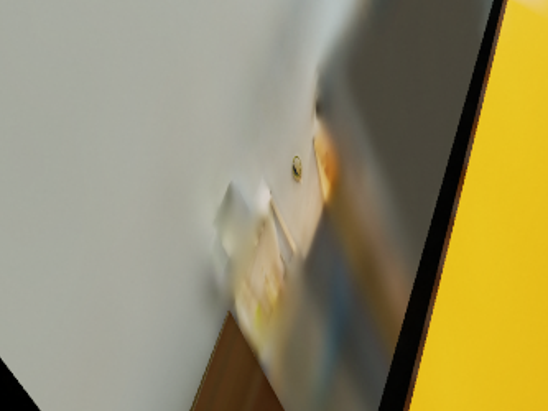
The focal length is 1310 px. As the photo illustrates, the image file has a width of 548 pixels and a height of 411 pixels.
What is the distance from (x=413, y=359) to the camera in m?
4.174

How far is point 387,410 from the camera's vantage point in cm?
406.9

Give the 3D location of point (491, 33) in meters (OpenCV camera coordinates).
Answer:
(0.843, -0.668, 5.159)

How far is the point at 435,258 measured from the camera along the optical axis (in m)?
4.440

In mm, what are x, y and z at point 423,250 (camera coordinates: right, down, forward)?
(507, 154, 4483)

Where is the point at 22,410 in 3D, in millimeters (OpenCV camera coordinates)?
(-433, 353, 2235)

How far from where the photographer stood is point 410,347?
4.210m

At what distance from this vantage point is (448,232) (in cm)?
452.6

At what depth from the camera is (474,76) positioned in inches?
197.51

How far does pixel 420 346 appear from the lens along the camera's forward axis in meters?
4.219

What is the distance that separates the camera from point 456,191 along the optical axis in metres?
4.628

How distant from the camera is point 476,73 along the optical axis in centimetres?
502.7
